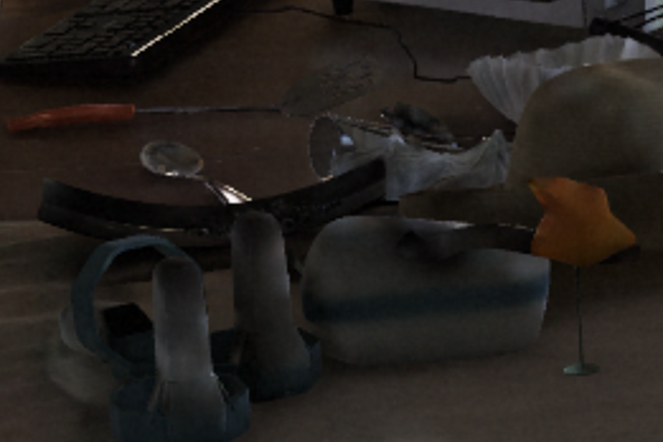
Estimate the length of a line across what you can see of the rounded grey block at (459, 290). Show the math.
True size ≈ 17.0 cm
Opposite edges: (299, 290), (548, 290)
Size in the image = 548 - 299 = 249 px
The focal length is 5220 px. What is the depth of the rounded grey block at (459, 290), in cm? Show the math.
Distance = focal length · true size / size in the image = 5220 · 17.0 / 249 = 356.4 cm
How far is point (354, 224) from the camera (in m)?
3.575
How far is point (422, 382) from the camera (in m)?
3.540
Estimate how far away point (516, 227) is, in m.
3.609
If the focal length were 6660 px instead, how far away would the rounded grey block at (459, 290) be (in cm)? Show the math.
Distance = focal length · true size / size in the image = 6660 · 17.0 / 249 = 454.7 cm
